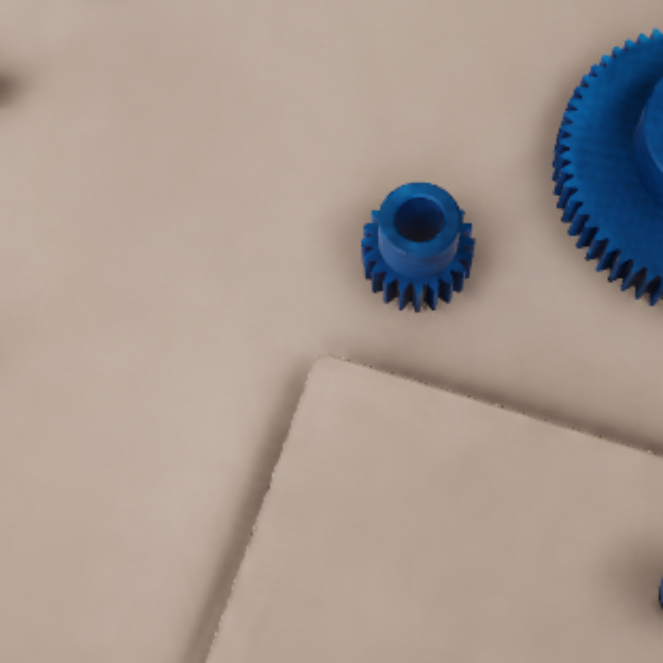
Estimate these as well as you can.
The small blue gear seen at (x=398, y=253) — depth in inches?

7.2 inches

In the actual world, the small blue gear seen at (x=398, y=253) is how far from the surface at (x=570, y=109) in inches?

2.1 inches

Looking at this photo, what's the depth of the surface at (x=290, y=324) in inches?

7.9 inches

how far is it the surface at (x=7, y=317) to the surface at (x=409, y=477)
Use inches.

3.5 inches

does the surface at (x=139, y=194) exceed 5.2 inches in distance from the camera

Yes

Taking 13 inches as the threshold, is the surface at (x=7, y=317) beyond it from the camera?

No

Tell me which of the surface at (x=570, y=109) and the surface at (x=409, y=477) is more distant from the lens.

The surface at (x=570, y=109)

